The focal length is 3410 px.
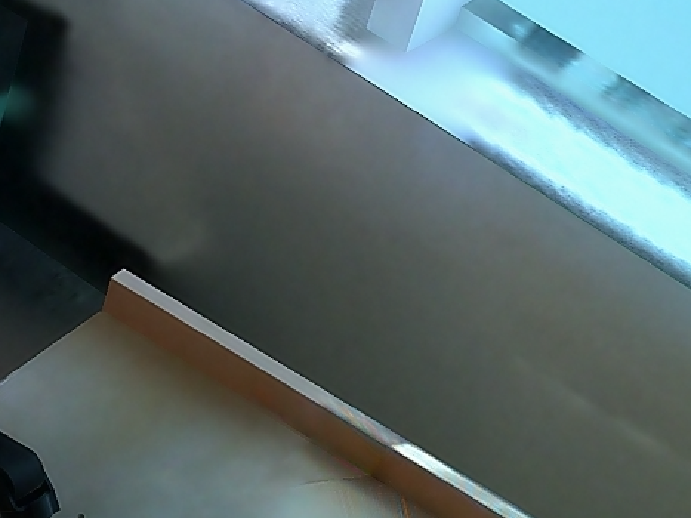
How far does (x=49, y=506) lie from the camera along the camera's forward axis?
13.832 feet

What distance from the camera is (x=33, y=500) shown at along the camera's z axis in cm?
419.6

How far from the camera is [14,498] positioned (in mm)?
4183

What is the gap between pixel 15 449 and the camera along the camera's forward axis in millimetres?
4215
